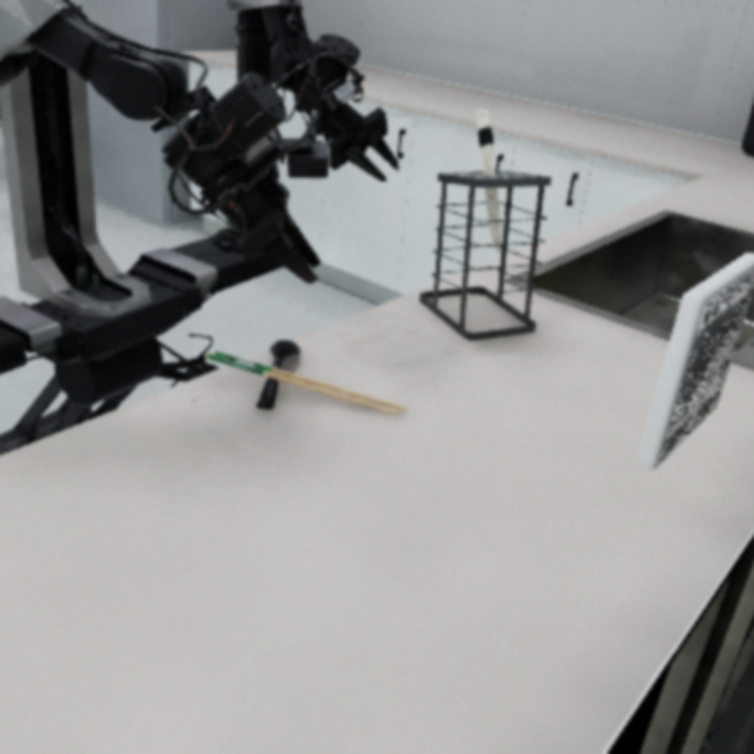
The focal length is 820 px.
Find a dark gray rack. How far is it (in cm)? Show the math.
Location: (455, 178)
Opposite edges: (436, 249), (539, 261)
Apparent size = √((539 - 436)² + (261 - 249)²) = 104 px
Actual size ≈ 14.8 cm
Depth = focal length · actual size / apparent size = 820 · 14.8 / 104 = 116.7 cm
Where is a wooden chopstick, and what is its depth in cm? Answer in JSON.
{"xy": [233, 359], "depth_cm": 95.4}
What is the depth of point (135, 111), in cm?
79.3
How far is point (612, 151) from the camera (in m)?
2.400
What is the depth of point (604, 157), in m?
2.423
